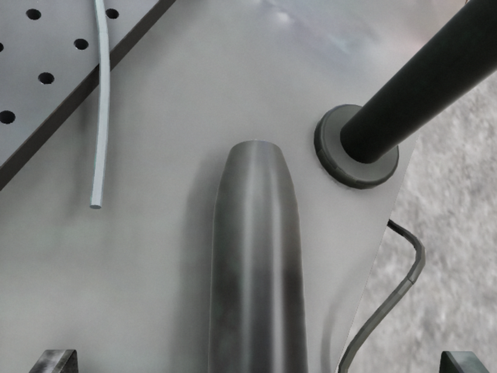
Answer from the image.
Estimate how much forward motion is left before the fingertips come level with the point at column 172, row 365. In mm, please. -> approx. 53 millimetres
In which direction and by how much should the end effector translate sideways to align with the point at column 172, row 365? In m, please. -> left by 0.033 metres
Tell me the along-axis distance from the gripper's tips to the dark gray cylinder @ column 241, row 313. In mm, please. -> approx. 41 millimetres
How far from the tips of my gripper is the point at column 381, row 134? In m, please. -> approx. 0.136 metres
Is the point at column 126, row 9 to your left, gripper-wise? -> yep
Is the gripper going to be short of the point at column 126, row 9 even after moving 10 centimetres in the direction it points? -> yep
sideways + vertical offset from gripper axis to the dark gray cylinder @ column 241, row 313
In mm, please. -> left by 4 millimetres, then down by 12 millimetres
